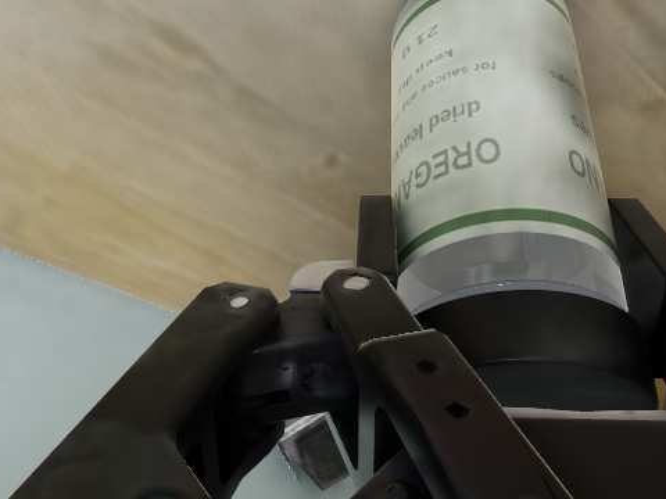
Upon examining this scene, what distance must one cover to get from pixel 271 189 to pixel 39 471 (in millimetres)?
187

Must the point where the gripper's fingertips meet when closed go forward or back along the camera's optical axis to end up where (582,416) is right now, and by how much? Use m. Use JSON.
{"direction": "back", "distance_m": 0.072}

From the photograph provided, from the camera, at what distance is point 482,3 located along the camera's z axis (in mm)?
177

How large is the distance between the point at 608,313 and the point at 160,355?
0.076 m

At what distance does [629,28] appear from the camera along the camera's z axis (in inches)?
8.13

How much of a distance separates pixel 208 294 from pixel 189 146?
0.138 m

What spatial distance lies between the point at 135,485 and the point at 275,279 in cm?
23.2

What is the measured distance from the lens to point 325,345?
12.2cm

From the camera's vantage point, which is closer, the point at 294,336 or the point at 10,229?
the point at 294,336

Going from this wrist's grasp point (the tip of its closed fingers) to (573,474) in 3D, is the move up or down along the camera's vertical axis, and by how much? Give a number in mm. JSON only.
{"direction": "down", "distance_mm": 30}

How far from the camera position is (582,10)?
202 mm

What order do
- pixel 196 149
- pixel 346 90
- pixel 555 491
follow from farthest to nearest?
pixel 196 149, pixel 346 90, pixel 555 491

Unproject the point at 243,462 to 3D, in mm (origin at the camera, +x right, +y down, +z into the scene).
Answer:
(-14, 34, 121)

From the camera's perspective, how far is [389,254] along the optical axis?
5.54 inches

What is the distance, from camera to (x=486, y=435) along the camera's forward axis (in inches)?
3.39

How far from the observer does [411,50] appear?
18.2 centimetres

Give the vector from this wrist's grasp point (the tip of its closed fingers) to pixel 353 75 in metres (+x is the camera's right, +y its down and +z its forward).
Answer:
(-0.029, -0.047, 0.051)

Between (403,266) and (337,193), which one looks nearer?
(403,266)

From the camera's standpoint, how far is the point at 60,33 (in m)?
0.214

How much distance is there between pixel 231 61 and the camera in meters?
0.220

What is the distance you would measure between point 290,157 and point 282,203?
0.025m

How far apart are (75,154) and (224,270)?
0.267 ft

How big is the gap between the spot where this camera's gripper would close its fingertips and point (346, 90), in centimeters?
7.8

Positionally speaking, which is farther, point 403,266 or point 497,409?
point 403,266

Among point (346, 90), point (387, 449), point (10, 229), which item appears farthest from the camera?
point (10, 229)

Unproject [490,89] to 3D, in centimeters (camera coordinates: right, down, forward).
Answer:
(3.3, -3.4, 16.1)

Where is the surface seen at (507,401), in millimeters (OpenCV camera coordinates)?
(31, 27, 137)
